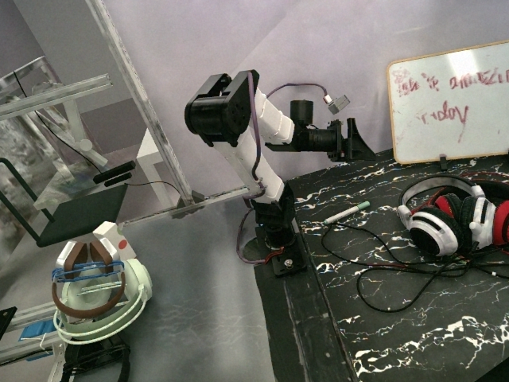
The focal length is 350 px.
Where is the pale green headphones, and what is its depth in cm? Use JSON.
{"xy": [136, 295], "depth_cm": 70.6}
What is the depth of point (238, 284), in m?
0.762
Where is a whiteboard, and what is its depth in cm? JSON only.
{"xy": [468, 119], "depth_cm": 87.9}
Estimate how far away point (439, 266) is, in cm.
66.8
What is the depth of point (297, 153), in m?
1.055
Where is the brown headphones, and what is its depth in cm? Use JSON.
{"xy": [76, 258], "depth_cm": 68.4}
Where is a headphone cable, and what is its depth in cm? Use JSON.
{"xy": [453, 259], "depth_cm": 66.7}
